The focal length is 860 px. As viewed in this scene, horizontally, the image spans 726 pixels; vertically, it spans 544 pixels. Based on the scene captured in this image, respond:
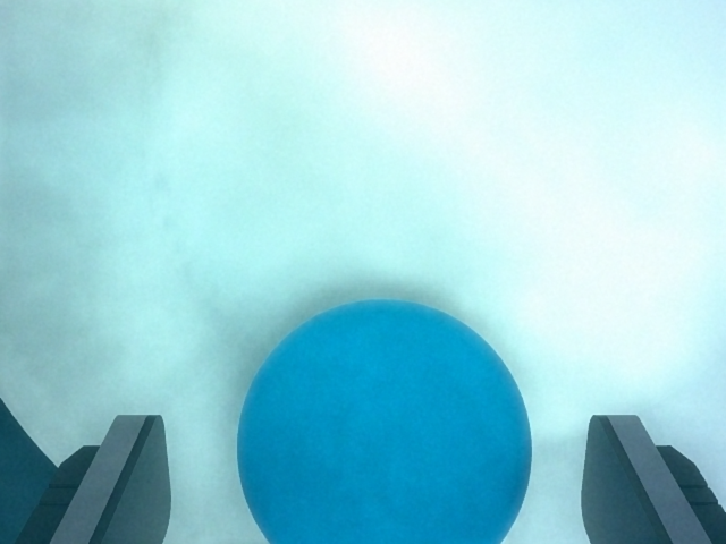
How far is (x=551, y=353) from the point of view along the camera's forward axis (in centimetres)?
16.9

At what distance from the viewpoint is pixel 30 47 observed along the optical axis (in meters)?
0.14

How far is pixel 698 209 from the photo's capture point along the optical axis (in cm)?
15.8

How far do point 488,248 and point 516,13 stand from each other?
0.04 meters

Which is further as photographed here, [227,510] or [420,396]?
[227,510]

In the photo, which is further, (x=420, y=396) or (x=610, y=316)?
(x=610, y=316)

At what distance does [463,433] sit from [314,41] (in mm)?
71

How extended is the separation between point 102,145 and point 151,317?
0.03 m

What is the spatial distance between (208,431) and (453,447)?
62 millimetres

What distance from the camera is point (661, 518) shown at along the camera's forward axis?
0.11 meters

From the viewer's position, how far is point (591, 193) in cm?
15.7

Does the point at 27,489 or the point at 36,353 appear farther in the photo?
the point at 27,489

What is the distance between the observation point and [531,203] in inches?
6.22

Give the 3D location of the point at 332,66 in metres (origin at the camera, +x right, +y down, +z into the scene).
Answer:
(-0.005, -0.036, 0.150)

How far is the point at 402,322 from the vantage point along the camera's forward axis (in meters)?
0.14

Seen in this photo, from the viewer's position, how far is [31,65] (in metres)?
0.14

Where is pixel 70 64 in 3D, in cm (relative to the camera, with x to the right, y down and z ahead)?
(-4.9, -3.5, 14.3)
